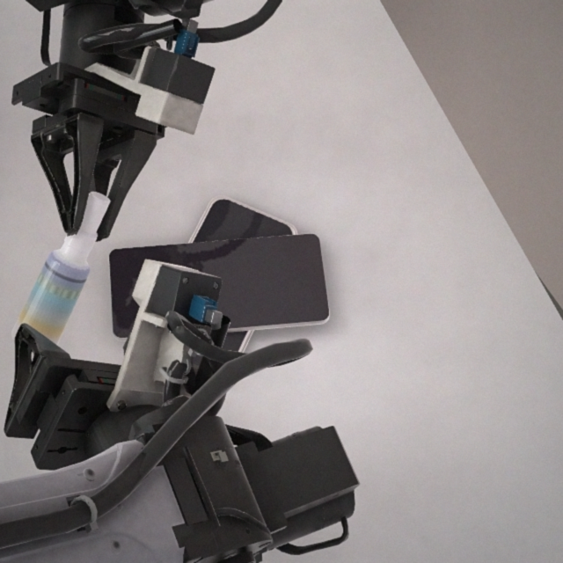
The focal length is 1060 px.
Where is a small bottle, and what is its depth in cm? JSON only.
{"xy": [57, 305], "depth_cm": 72.5}
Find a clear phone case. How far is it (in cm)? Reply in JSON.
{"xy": [208, 208], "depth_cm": 85.5}
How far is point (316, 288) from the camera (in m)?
0.827
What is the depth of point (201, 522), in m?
0.484
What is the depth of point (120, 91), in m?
0.719
